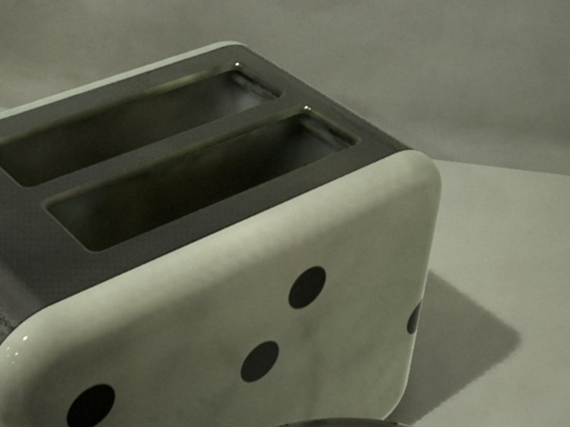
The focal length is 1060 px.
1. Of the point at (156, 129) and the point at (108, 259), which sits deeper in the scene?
The point at (156, 129).
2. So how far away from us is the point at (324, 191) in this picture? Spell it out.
Four hundred fifty-six millimetres.
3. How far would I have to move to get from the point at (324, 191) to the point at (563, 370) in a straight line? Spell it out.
Two hundred seventy millimetres.
